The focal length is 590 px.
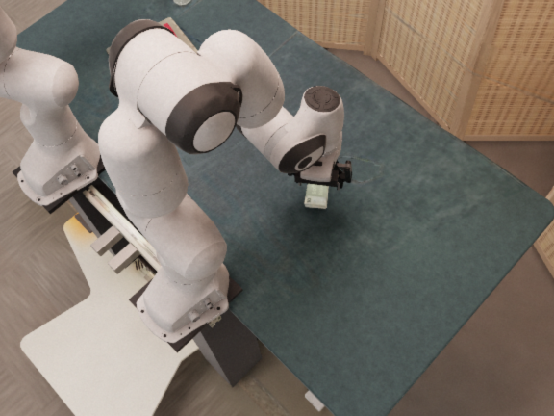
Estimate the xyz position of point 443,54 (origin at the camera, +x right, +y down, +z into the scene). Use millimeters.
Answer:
(602, -554, 2143)

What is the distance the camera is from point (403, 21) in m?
2.27

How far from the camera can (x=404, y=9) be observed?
7.291 ft

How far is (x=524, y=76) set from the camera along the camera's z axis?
2045mm

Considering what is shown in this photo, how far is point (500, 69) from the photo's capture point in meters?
2.02

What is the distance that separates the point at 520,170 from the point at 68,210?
70.39 inches

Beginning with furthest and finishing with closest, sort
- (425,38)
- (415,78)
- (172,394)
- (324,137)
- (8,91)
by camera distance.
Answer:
(415,78)
(425,38)
(172,394)
(8,91)
(324,137)

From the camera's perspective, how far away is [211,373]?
2008 mm

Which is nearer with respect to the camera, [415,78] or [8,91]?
[8,91]

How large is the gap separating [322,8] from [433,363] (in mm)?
1449

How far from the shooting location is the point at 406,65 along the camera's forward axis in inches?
94.97

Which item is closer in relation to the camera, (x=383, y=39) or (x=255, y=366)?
(x=255, y=366)

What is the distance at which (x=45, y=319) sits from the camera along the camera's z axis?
6.956ft

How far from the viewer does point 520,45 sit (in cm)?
192.4

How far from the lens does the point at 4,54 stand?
1.11 metres

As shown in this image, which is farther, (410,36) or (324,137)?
(410,36)

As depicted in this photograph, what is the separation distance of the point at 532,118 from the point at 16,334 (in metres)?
2.06

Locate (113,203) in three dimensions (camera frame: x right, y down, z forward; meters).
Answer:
(-0.472, -0.012, 1.677)

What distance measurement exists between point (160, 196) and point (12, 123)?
6.413 ft

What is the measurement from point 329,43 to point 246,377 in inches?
57.86

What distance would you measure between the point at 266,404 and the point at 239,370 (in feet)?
0.54

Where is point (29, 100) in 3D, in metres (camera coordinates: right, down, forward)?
(-0.519, -0.225, 1.215)

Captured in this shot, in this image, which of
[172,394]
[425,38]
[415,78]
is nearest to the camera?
[172,394]
